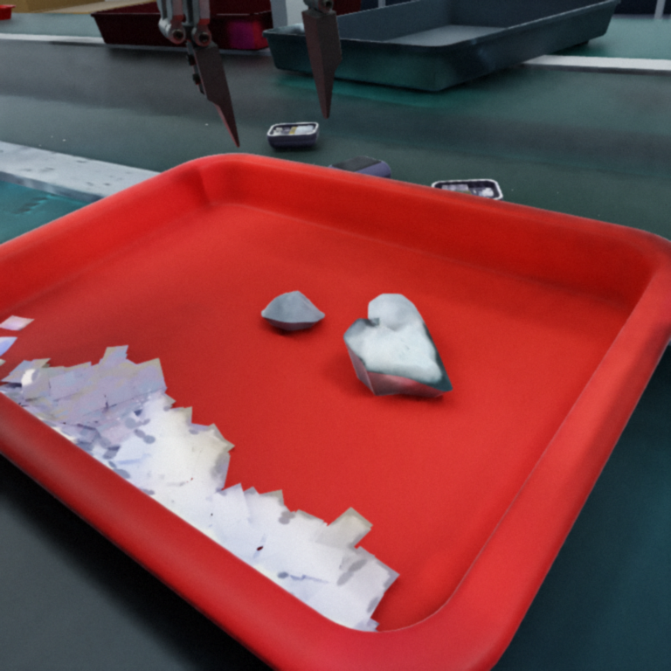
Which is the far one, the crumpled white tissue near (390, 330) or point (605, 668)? crumpled white tissue near (390, 330)
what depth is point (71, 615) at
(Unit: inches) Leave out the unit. 7.3
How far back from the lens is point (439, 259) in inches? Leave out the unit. 13.1
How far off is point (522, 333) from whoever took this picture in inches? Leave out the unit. 10.8
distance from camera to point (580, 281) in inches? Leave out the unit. 11.5
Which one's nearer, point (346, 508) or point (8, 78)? point (346, 508)
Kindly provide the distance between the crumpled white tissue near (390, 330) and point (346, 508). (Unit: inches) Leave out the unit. 3.1
